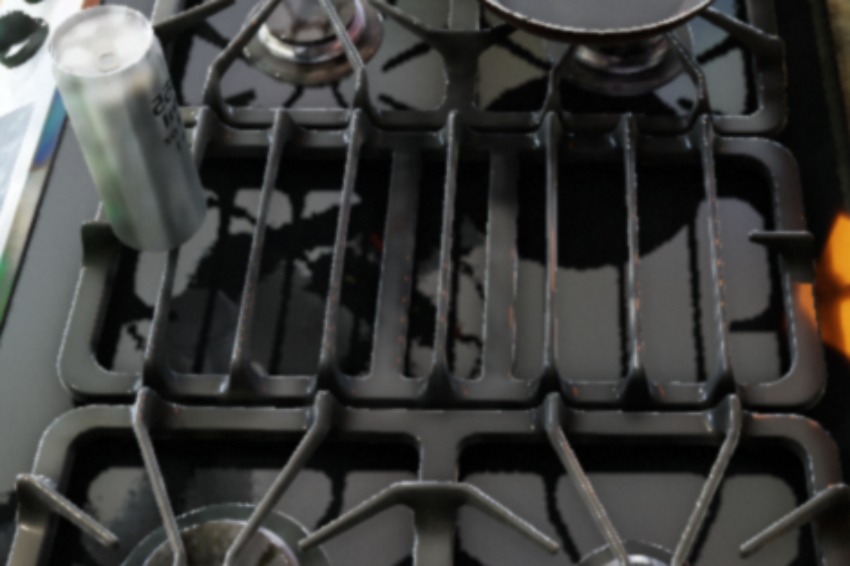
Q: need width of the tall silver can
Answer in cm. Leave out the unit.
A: 5.7
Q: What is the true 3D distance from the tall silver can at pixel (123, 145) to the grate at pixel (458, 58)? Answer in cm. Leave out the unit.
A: 28.2
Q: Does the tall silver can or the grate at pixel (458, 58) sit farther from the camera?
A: grate
